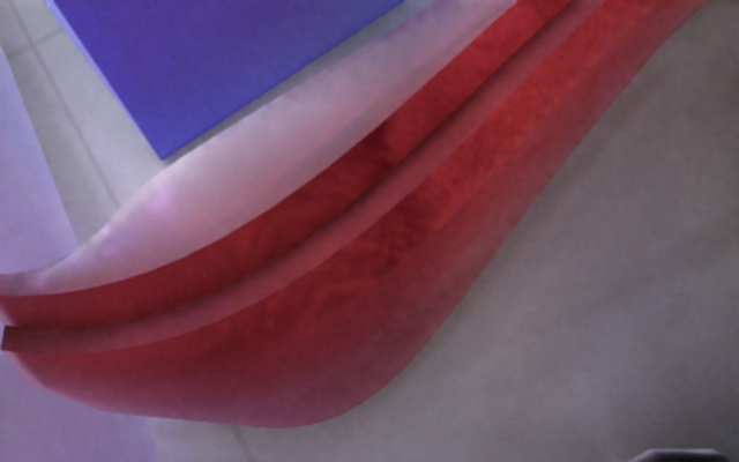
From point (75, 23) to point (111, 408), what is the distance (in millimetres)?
344

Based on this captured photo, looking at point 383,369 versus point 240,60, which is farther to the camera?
point 240,60

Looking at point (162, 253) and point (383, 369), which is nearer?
point (162, 253)

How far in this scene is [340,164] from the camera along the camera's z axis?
26.9 cm

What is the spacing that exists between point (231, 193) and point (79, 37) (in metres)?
0.344

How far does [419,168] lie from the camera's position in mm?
271

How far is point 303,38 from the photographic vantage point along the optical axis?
74.6 centimetres

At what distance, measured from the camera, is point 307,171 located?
0.276 m

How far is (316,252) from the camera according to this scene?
259 mm

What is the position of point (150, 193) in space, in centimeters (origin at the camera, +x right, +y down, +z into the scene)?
(-12.4, -2.1, 43.2)

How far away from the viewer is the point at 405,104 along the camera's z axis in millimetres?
279

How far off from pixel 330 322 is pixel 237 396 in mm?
69

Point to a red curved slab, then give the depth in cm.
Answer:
(173, 299), 27.5 cm

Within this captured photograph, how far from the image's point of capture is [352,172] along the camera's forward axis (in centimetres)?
27.3

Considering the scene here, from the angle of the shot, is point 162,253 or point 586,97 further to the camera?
point 586,97

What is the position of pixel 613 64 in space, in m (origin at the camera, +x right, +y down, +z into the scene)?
(0.113, -0.078, 0.355)

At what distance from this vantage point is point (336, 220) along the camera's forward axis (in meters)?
0.270

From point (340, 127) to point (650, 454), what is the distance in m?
0.170
